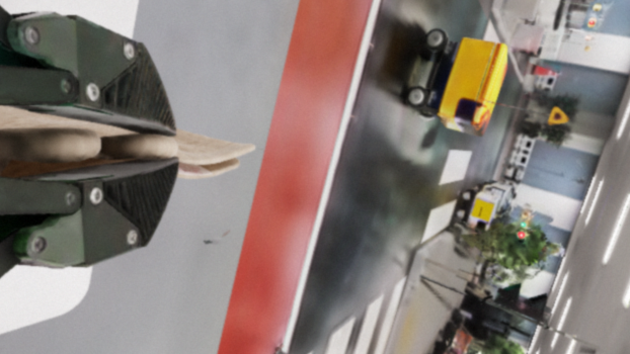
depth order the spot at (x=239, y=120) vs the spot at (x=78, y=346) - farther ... spot at (x=239, y=120)
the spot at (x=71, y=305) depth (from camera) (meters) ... 0.66
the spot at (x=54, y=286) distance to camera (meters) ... 0.63
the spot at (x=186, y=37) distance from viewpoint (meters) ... 1.70
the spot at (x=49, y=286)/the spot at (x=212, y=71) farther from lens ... spot at (x=212, y=71)
